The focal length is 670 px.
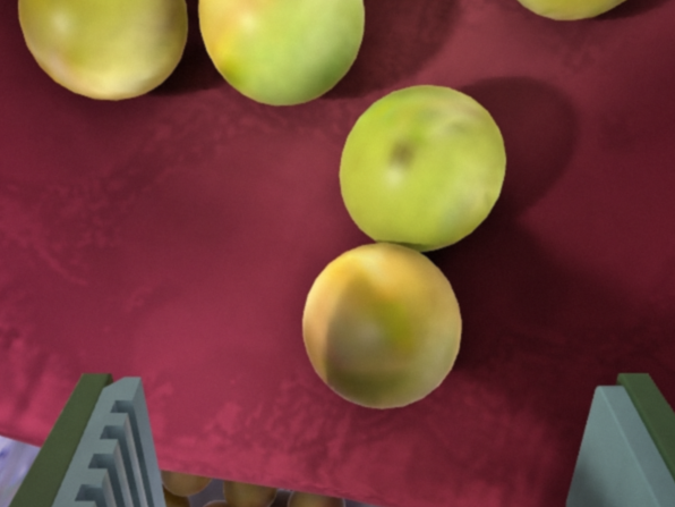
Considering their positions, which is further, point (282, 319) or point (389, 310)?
point (282, 319)

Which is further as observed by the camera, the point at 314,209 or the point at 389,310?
the point at 314,209

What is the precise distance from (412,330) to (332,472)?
0.047 m

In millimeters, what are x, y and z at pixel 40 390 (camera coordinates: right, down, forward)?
(-57, 26, 130)

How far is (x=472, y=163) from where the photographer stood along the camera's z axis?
117 millimetres

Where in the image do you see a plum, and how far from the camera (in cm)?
[367, 314], 11.4 cm

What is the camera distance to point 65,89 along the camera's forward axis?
14.1cm

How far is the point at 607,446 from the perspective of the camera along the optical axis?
78mm

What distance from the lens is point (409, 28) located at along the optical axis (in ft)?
0.494

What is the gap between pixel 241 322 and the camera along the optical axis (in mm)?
143

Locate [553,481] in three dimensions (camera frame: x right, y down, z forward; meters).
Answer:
(0.042, 0.044, 0.131)

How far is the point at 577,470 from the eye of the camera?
0.290 ft

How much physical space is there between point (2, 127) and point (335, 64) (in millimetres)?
68

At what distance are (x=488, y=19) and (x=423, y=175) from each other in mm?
56

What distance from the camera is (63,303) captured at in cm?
13.3

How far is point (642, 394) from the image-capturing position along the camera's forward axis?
0.079 m

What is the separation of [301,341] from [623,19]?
101mm
